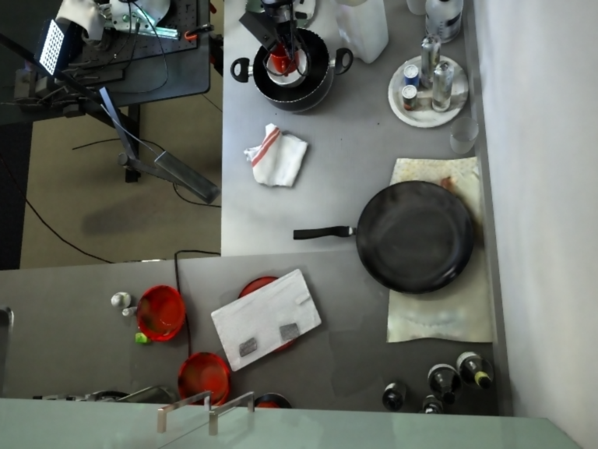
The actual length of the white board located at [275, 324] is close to 1.0ft.
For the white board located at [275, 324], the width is 0.6ft.
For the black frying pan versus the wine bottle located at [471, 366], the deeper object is the black frying pan.
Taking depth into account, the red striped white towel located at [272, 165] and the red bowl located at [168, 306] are 1.8ft apart.
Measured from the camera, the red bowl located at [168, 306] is 4.8ft away.
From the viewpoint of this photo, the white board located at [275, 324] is 4.4ft away.
